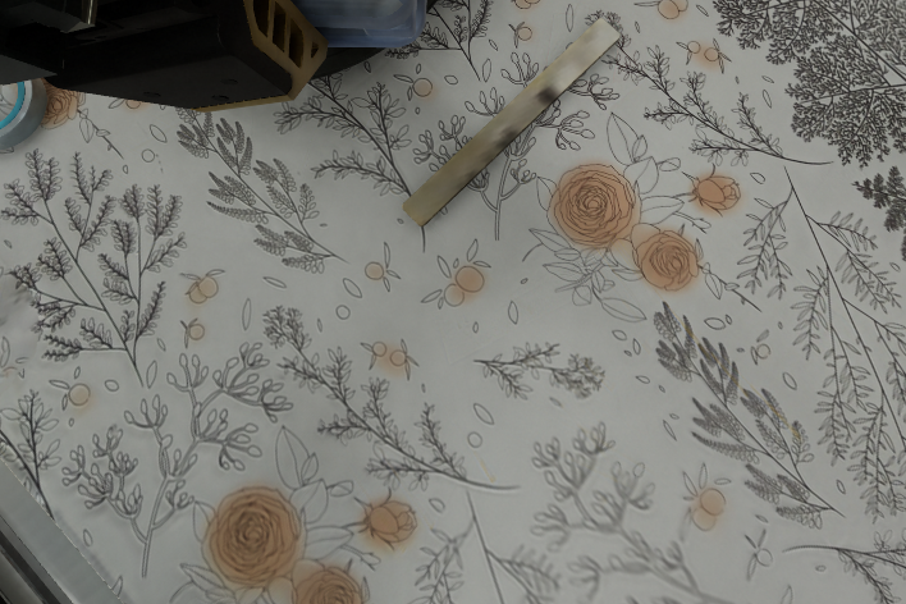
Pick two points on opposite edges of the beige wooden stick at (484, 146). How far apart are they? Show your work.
Physical size ≈ 13.0 cm
Endpoints: (410, 217), (612, 27)
Size in pixels = √((612 − 410)² + (217 − 27)²) = 277 px
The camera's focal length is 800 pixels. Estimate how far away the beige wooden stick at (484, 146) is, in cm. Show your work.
Distance = focal length × physical size ÷ size in pixels = 800 × 13.0 ÷ 277 = 37.5 cm
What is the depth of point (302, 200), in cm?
36.2
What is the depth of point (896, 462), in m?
0.34
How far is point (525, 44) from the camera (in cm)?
37.9
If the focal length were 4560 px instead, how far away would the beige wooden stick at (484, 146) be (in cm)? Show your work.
Distance = focal length × physical size ÷ size in pixels = 4560 × 13.0 ÷ 277 = 214.0 cm
